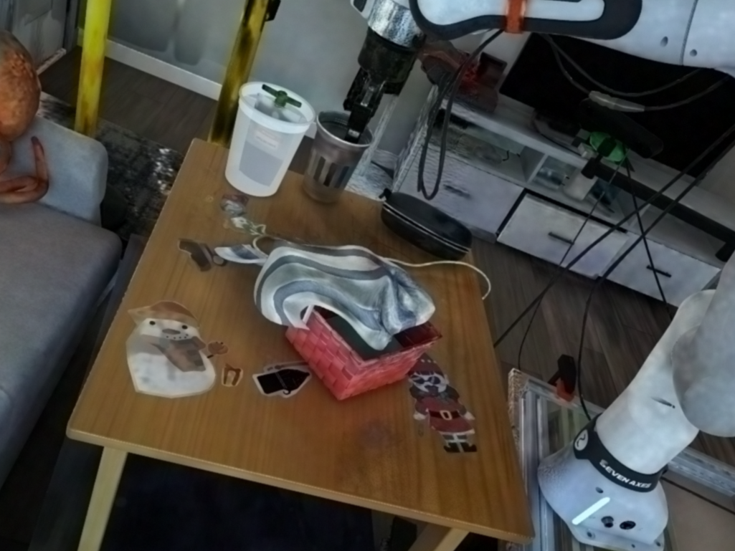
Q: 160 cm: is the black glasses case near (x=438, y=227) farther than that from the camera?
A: No
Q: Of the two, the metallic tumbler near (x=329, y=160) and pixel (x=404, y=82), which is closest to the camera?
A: The metallic tumbler near (x=329, y=160)
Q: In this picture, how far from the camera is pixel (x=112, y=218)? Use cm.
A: 223.0 cm
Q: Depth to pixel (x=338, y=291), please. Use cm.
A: 69.9 cm
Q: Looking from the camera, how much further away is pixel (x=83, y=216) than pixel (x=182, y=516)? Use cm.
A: 51.0 cm
